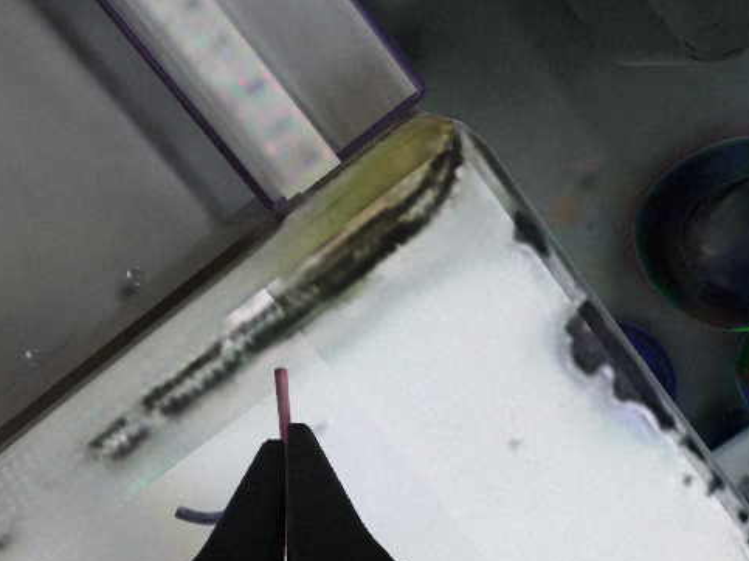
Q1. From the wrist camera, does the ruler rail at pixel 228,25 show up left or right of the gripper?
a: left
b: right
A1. a: left

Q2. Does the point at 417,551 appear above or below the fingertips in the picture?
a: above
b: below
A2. b: below

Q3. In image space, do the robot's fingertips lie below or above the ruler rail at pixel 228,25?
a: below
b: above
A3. a: below

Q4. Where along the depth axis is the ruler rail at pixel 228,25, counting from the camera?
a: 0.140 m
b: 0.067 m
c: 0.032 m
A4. a: 0.140 m

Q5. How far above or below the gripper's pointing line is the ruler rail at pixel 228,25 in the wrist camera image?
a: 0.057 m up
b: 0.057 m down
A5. a: 0.057 m up

